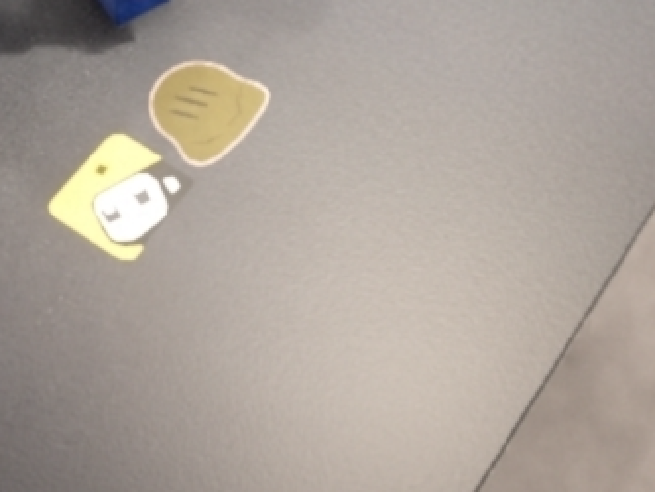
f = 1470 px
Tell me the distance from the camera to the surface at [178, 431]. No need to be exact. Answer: 57 centimetres
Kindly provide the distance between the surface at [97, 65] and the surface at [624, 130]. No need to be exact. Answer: 23 centimetres
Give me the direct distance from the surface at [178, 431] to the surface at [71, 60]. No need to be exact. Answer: 18 centimetres
